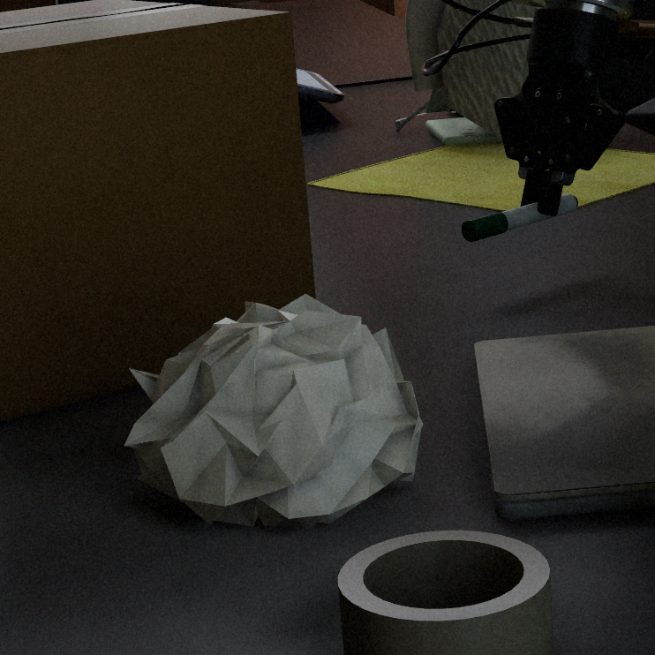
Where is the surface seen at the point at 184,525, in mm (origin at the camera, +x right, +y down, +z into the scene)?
(-85, 117, 985)

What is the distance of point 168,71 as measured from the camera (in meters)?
1.209

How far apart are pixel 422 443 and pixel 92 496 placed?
0.216 m

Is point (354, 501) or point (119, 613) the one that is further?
point (354, 501)

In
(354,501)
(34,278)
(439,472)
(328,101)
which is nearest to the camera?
(354,501)

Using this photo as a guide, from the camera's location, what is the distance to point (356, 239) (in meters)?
1.657

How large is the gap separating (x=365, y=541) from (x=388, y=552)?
0.423ft

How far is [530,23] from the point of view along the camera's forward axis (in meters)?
1.486

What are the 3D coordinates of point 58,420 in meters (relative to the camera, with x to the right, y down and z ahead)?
(-0.192, 0.067, 1.191)

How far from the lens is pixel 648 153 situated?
194.9 centimetres

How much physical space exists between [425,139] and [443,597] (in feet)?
4.573

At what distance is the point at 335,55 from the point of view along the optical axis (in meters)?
3.117

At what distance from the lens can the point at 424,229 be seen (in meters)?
1.674

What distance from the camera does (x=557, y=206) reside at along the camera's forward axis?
1.457 meters

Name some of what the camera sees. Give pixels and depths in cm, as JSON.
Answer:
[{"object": "yellow cloth", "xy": [469, 176], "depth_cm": 190.4}, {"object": "marker", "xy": [519, 219], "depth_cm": 143.5}, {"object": "crumpled white ball", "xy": [316, 402], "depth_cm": 93.7}]

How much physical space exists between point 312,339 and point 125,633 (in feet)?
0.702

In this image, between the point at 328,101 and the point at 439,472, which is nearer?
the point at 439,472

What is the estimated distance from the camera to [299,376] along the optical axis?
0.936 metres
